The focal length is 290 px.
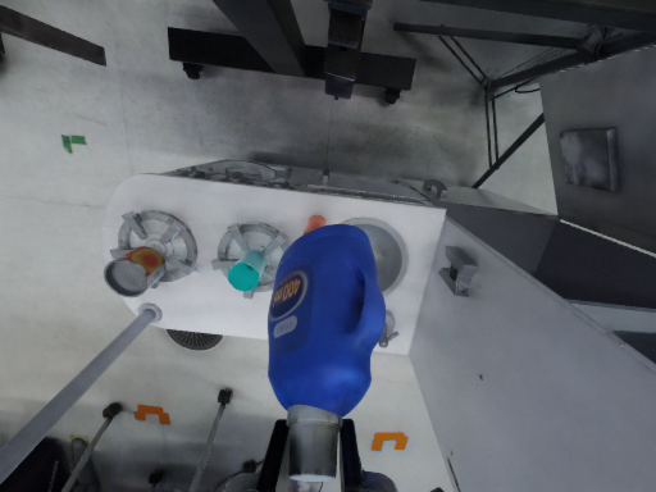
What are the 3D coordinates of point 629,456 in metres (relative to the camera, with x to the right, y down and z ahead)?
(0.180, 0.125, 0.171)

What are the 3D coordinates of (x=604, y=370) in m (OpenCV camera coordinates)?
(0.184, 0.083, 0.192)

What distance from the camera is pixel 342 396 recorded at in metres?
0.123

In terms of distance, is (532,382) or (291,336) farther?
(532,382)

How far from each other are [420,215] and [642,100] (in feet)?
0.923

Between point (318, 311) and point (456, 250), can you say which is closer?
point (318, 311)

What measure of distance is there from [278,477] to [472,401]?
319 millimetres

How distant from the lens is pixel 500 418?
0.943 ft

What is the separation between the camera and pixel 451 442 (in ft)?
1.230

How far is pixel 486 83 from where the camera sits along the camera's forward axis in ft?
2.523

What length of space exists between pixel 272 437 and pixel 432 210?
427 mm

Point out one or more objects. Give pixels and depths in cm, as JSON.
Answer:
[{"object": "blue bottle", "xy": [328, 365], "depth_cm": 12.4}, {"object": "peach can", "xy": [156, 270], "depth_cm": 46.5}]

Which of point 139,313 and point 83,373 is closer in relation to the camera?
point 83,373

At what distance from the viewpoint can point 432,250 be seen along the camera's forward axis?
19.65 inches

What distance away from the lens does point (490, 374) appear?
0.312 m

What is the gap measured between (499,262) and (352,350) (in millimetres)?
261

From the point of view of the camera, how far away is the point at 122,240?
1.611 ft

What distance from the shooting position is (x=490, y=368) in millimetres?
313
